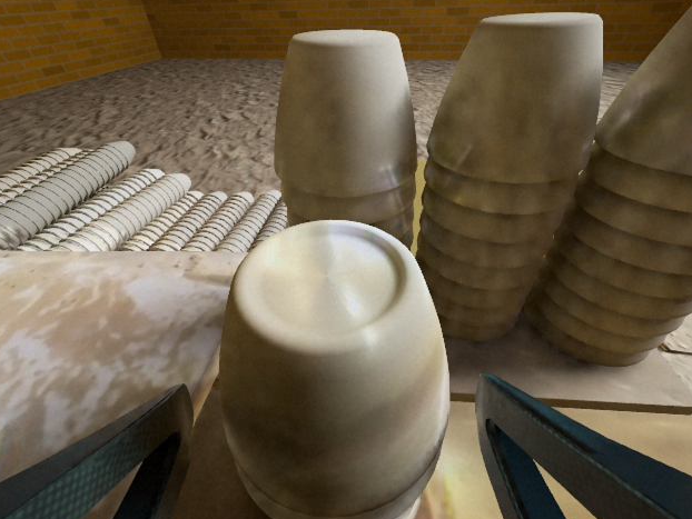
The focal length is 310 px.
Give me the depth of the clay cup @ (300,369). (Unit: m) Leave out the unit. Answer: 0.053
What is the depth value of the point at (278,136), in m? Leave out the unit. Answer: 0.128
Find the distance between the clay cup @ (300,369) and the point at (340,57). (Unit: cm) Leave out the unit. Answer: 10.0
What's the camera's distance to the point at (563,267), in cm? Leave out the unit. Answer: 16.4
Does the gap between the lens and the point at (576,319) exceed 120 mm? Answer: Yes
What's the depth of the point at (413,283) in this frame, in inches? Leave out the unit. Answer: 2.5
